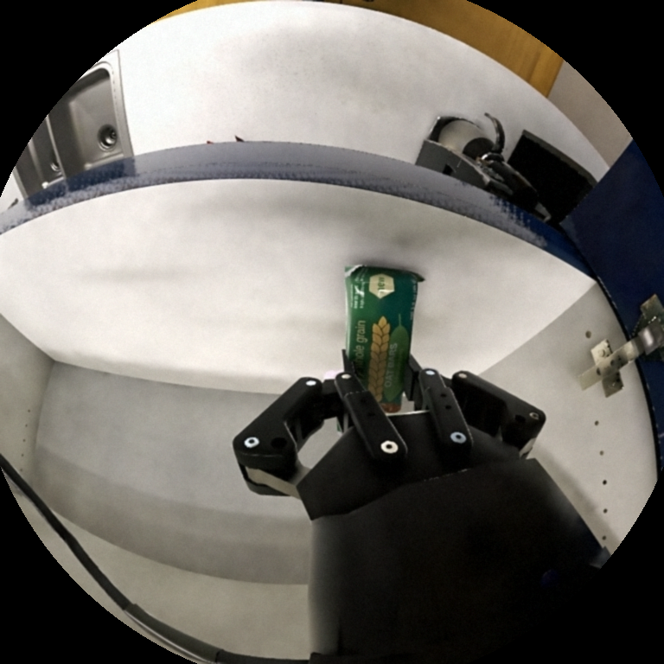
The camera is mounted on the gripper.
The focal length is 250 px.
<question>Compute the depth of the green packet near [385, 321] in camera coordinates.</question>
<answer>13.7 cm</answer>
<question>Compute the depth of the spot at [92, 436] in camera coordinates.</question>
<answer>25.8 cm</answer>
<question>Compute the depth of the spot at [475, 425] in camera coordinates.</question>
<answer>11.0 cm</answer>
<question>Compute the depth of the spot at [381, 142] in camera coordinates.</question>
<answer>55.9 cm</answer>
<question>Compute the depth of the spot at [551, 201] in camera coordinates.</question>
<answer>39.6 cm</answer>
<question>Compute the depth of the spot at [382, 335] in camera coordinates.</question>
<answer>14.1 cm</answer>
